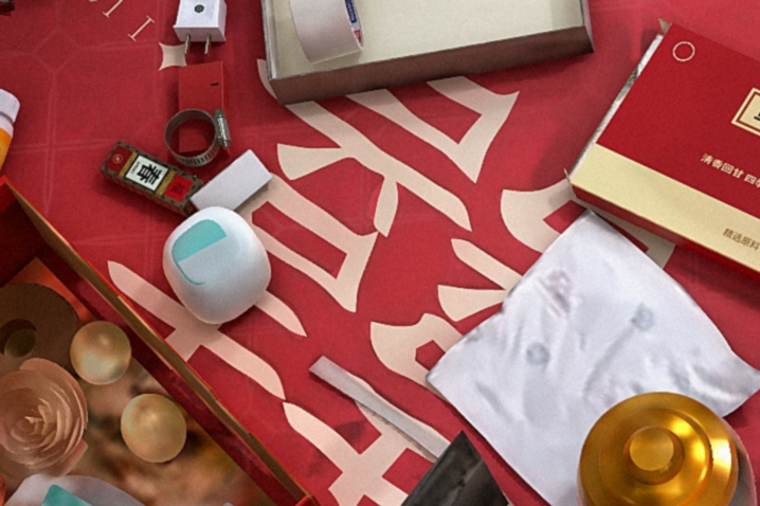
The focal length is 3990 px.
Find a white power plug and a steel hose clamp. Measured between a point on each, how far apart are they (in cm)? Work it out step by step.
White power plug: at (190, 22), depth ~ 261.9 cm
Steel hose clamp: at (218, 116), depth ~ 257.9 cm
Gap in the image plane ~ 6.7 cm
Depth gap = 261.9 - 257.9 = 4.0 cm
Total distance = sqrt(gap in the image plane**2 + depth gap**2) = sqrt(6.7**2 + 4.0**2) = 7.8 cm
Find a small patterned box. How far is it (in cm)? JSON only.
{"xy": [166, 176], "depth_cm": 258.5}
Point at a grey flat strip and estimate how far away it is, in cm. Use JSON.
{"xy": [412, 429], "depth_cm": 249.5}
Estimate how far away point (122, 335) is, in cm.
252.2
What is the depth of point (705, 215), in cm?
249.2
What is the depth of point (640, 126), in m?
2.52
